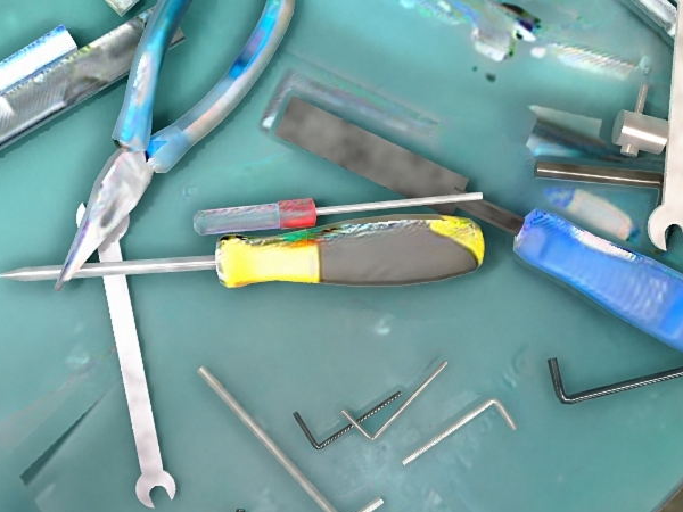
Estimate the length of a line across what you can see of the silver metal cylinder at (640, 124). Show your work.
Actual size ≈ 2.5 cm
Edges: (621, 109), (665, 144)
Apparent size = √((665 - 621)² + (144 - 109)²) = 56 px
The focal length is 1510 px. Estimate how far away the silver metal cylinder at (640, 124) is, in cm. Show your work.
Distance from the camera = focal length · actual size / apparent size = 1510 · 2.5 / 56 = 67.4 cm
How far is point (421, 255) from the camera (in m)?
0.648
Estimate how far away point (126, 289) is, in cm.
65.5
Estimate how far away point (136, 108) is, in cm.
63.1
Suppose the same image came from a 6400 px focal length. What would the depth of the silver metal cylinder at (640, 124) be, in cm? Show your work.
Distance from the camera = focal length · actual size / apparent size = 6400 · 2.5 / 56 = 285.7 cm
